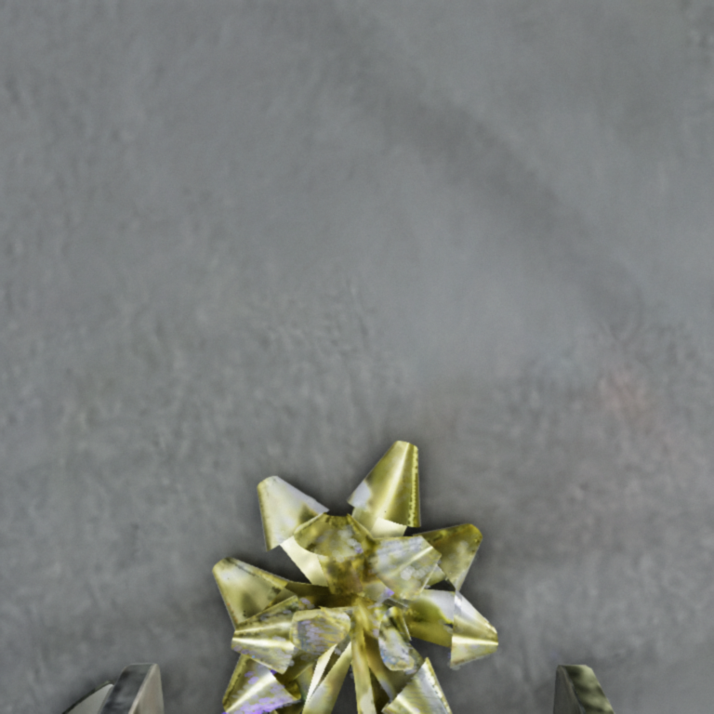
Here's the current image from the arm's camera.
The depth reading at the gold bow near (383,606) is 5.1 inches.
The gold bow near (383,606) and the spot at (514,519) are 1.7 inches apart.
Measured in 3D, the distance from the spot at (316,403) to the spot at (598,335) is 3.0 inches.
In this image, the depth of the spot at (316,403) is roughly 5.5 inches.
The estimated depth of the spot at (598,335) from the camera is 5.5 inches.
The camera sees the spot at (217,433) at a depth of 5.6 inches.
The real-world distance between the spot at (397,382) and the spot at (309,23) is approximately 3.6 inches.
